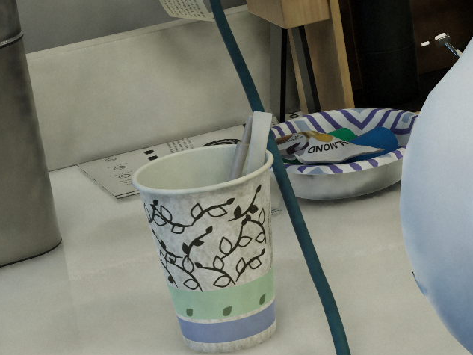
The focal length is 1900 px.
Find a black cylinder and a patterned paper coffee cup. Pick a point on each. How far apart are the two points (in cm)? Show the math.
Black cylinder: pixel (392, 78), depth ≈ 161.2 cm
Patterned paper coffee cup: pixel (224, 277), depth ≈ 116.7 cm
Gap in the image plane ≈ 20.4 cm
Depth gap = 161.2 - 116.7 = 44.5 cm
Straight-line distance = √(gap in the image plane² + depth gap²) = √(20.4² + 44.5²) = 49.0 cm
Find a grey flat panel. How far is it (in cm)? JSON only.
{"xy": [276, 102], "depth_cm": 165.1}
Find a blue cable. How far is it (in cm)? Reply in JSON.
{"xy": [272, 146], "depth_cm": 126.9}
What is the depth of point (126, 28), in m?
1.652
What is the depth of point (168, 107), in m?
1.657
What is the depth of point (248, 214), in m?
1.160
